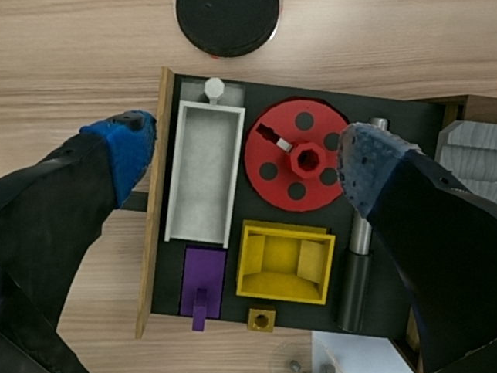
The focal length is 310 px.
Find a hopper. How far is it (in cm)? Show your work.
Position in the image: (319, 257)
Endpoints: (239, 256), (330, 266)
Span in the image = sqrt((330 - 239)^2 + (266 - 256)^2) = 92 px
True span: about 6.1 cm
Distance from the camera = focal length * true span / span in the image = 310 * 6.1 / 92 = 20.6 cm
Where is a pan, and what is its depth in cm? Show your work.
Position in the image: (202, 177)
Endpoints: (196, 240), (215, 78)
Span in the image = sqrt((215 - 196)^2 + (240 - 78)^2) = 163 px
True span: about 10.7 cm
Distance from the camera = focal length * true span / span in the image = 310 * 10.7 / 163 = 20.3 cm
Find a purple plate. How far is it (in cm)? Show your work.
Position in the image: (199, 289)
Endpoints: (182, 287), (221, 291)
Span in the image = sqrt((221 - 182)^2 + (291 - 287)^2) = 39 px
True span: about 2.8 cm
Distance from the camera = focal length * true span / span in the image = 310 * 2.8 / 39 = 22.3 cm
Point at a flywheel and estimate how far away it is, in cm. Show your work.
Position in the image: (319, 171)
Endpoints: (289, 210), (298, 99)
Span in the image = sqrt((298 - 289)^2 + (210 - 99)^2) = 111 px
True span: about 7.6 cm
Distance from the camera = focal length * true span / span in the image = 310 * 7.6 / 111 = 21.2 cm
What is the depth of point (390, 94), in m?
0.263
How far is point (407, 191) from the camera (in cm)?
8.7
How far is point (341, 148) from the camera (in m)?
0.114
